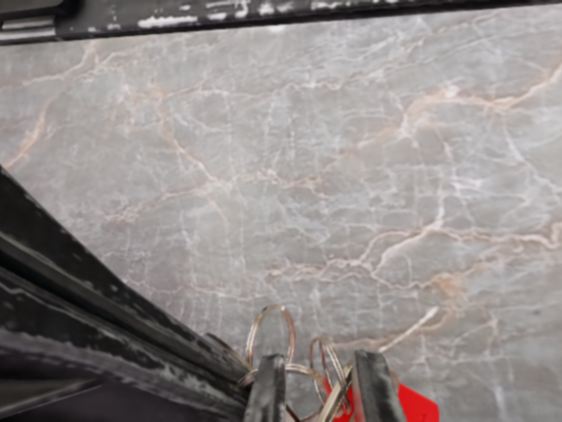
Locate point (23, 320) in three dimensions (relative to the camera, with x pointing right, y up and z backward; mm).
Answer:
(-43, -18, -76)

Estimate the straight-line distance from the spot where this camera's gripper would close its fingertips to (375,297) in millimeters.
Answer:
118

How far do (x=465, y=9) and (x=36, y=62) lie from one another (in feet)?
0.986

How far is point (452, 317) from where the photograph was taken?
0.198 metres

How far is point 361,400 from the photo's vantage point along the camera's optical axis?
0.081 meters

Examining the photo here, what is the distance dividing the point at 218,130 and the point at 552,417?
0.217 meters

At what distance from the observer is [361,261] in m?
0.218

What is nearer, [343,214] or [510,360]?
[510,360]

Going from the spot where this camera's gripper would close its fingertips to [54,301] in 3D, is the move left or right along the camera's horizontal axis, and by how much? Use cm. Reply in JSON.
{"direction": "left", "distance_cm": 5.0}

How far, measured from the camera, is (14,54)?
0.350 metres

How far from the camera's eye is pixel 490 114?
205mm

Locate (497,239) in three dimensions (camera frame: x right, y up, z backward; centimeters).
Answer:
(9.7, -1.3, -19.5)

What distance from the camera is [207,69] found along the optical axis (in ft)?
0.902

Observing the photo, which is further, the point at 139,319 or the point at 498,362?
the point at 498,362

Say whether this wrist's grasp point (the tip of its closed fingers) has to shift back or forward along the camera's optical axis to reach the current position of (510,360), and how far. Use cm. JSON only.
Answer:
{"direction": "forward", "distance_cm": 8.6}

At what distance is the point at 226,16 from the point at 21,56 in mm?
181

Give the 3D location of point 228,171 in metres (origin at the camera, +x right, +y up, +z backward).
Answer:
(-0.030, 0.023, -0.257)

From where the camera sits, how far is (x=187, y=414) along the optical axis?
0.098m

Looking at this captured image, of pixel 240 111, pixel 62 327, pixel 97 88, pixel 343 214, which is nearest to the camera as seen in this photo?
pixel 62 327

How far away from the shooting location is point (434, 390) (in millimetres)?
196

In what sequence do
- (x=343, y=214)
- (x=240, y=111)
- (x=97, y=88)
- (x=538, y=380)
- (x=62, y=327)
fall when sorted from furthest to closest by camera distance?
(x=97, y=88)
(x=240, y=111)
(x=343, y=214)
(x=538, y=380)
(x=62, y=327)

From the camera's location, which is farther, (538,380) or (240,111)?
(240,111)

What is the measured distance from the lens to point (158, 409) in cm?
9.7

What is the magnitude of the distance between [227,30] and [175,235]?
0.425 ft

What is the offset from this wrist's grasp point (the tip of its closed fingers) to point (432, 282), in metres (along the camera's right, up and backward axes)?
(0.062, 0.009, -0.103)

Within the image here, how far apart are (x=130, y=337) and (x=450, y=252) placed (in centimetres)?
15.7

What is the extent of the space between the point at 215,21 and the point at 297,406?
0.746 feet
